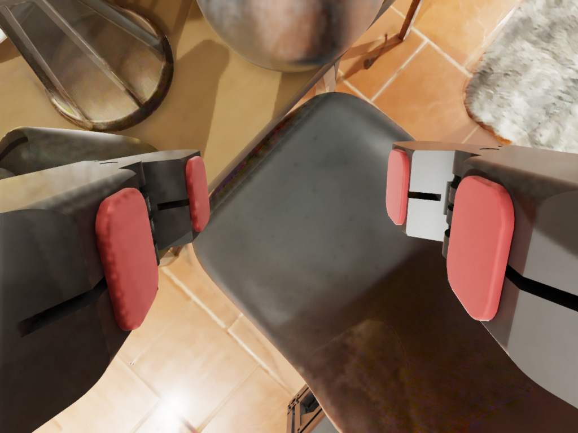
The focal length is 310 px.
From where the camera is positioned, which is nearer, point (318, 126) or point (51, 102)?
point (51, 102)

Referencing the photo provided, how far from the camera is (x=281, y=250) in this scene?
513 millimetres

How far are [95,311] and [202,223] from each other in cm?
8.5

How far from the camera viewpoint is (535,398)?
1.008ft

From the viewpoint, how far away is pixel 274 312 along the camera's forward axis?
48.8cm

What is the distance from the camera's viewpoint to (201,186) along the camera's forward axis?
0.488ft

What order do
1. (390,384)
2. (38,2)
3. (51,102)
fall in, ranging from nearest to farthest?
1. (38,2)
2. (51,102)
3. (390,384)

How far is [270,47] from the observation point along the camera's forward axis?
0.667ft

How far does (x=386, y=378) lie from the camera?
42.7cm

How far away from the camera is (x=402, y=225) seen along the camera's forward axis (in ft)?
0.47

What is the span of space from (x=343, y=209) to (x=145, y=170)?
16.77 inches

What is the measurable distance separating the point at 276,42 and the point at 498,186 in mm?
177

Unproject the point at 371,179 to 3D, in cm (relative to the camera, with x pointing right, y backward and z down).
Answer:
(14.0, -51.7, -6.2)

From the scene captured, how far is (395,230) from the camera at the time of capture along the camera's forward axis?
0.52 m

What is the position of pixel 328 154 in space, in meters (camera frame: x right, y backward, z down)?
(0.067, -0.519, -0.105)

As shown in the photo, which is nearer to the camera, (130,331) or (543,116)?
(130,331)

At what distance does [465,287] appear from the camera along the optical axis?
8.1 cm

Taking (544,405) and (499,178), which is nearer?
(499,178)

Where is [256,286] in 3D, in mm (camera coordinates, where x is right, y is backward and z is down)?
(-53, -498, 113)

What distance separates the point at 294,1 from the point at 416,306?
444 mm

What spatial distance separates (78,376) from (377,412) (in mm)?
421

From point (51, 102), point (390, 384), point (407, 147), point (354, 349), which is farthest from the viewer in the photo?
point (354, 349)

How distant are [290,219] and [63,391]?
45.9 cm
